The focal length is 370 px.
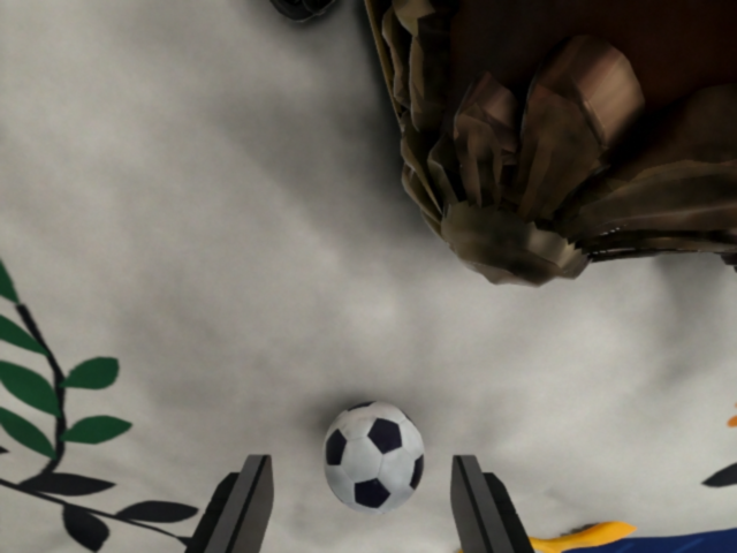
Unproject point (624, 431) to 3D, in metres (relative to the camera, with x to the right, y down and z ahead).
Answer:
(0.101, 0.061, 0.148)

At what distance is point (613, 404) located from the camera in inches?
5.50

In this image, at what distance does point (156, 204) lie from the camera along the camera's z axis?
0.100m

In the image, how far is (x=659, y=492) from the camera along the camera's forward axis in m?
0.168

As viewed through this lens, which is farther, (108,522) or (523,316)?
(108,522)

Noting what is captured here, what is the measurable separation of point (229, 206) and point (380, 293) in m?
0.050

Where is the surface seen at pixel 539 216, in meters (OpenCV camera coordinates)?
(0.025, -0.009, 0.054)

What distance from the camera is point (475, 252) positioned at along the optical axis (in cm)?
6.4

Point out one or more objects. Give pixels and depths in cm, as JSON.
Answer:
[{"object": "yellow toy magnifying glass", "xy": [598, 535], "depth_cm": 18.7}, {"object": "small soccer ball", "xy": [371, 433], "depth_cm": 12.0}]

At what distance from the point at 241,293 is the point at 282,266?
1.7 centimetres

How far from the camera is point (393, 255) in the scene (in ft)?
0.360

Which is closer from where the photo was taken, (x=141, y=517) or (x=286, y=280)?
(x=286, y=280)

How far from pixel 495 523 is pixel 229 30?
0.134 meters

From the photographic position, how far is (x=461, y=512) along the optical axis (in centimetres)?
11.6

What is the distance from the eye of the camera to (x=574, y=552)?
0.678ft

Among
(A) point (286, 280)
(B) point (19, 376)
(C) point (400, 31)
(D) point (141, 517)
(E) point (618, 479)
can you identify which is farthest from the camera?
(D) point (141, 517)

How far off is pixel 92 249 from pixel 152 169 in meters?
0.035

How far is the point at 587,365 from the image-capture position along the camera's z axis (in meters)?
0.129
